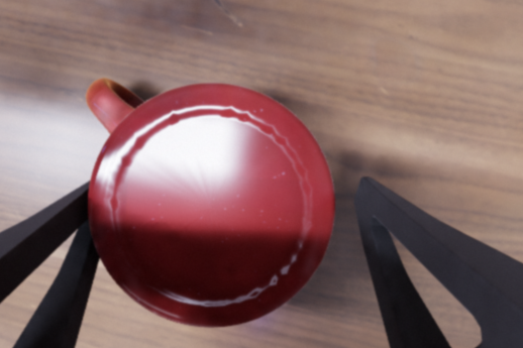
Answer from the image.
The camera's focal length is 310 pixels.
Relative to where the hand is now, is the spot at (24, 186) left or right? Looks like left.
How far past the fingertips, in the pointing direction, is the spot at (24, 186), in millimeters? Roughly 43 millimeters ahead of the tips.
